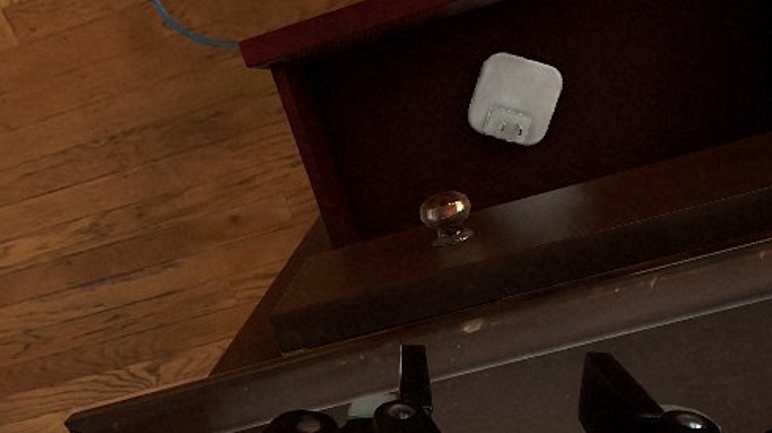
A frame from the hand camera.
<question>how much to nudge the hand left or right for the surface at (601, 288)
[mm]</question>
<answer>Around 39 mm right.</answer>
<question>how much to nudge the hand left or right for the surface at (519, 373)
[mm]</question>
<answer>Around 21 mm right.</answer>
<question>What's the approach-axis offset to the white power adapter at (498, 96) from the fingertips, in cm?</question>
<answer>28.3 cm more.</answer>
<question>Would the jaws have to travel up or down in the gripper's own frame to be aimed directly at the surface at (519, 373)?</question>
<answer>Shift down.</answer>
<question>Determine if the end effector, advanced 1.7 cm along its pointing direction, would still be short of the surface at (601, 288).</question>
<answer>yes</answer>
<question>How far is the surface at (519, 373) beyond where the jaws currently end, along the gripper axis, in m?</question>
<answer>0.063 m.</answer>
